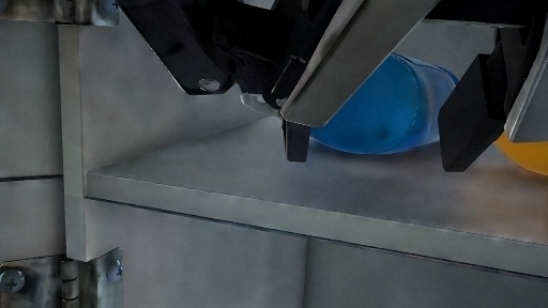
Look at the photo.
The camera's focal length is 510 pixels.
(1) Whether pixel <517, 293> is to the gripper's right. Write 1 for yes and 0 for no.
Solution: 1
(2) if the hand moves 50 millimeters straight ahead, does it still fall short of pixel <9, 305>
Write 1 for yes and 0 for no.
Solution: 0
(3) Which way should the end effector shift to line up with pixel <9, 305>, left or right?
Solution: Left
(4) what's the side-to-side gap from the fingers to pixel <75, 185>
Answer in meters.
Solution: Left: 0.10 meters
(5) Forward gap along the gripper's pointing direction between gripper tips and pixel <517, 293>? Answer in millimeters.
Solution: 243 millimeters
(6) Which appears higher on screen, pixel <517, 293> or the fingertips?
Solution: The fingertips
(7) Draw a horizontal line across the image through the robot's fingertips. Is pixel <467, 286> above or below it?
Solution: Below
